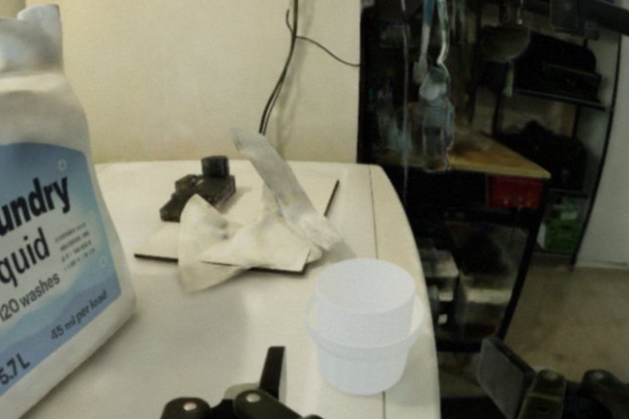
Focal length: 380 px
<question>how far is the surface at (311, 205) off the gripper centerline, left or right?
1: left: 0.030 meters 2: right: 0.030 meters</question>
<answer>1</answer>
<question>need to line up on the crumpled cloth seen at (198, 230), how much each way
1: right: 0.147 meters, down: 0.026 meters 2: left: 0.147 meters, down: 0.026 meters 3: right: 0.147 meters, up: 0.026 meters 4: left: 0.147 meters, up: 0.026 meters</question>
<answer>4</answer>
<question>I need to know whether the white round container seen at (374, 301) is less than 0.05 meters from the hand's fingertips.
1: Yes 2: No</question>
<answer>2</answer>
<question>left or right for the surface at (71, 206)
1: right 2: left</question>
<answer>2</answer>
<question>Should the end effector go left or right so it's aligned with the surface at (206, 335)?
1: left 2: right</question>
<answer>1</answer>
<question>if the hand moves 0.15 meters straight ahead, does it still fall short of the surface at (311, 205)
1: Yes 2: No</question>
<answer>1</answer>
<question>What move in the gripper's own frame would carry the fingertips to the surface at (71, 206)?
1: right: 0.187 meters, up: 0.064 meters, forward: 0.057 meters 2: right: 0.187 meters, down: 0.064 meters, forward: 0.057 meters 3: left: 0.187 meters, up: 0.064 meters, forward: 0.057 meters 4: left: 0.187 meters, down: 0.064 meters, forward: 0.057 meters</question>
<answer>3</answer>
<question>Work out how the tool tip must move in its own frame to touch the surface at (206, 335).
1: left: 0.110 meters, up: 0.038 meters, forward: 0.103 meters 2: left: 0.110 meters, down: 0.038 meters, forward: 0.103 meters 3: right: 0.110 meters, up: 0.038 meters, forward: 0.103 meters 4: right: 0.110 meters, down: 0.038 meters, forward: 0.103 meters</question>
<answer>2</answer>
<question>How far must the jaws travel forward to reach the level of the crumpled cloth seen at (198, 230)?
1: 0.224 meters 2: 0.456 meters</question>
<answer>1</answer>
